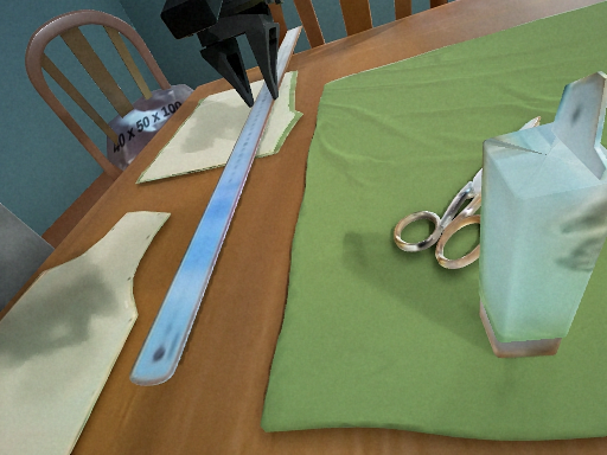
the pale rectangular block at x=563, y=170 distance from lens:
9.9 centimeters.
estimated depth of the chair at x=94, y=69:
119.6 centimeters.
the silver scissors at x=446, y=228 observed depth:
22.8 centimeters.
